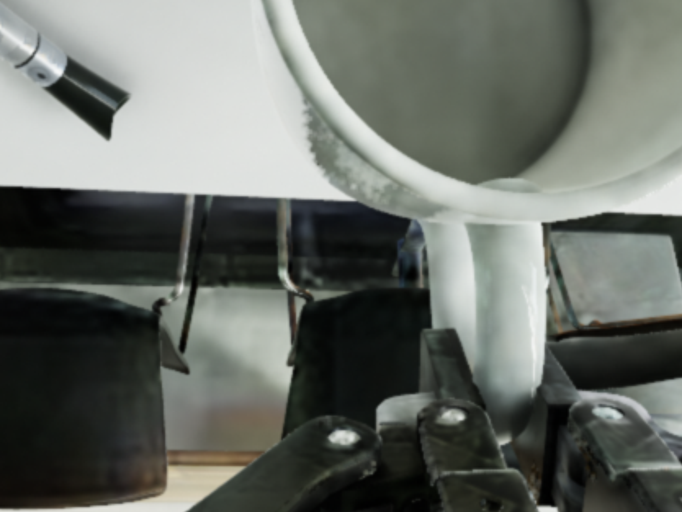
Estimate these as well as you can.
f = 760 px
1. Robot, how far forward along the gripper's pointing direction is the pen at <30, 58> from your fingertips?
12.7 centimetres
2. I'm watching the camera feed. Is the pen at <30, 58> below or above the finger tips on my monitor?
above
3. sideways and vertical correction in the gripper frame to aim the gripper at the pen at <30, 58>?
left 13.6 centimetres, up 6.0 centimetres
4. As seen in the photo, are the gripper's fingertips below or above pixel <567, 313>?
below
